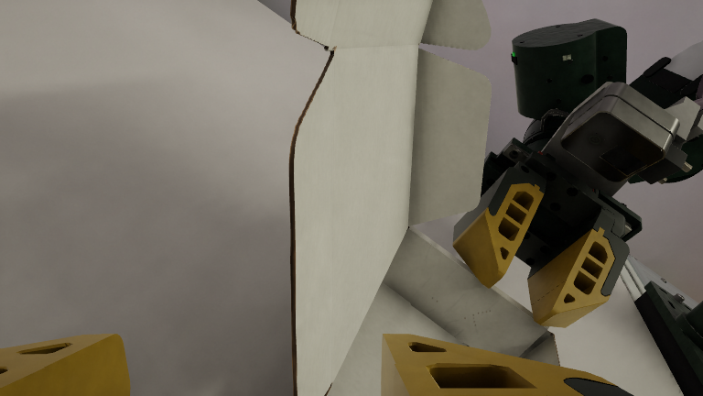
In the image from the wrist camera, what shift lines the gripper up on pixel 300,239? Answer: 0.008 m to the right and 0.019 m up
Lateral offset direction of pixel 344,365 relative to the TCP: left or right? Answer: Right
The distance from the gripper fingertips to pixel 583,363 is what? Answer: 0.345 m
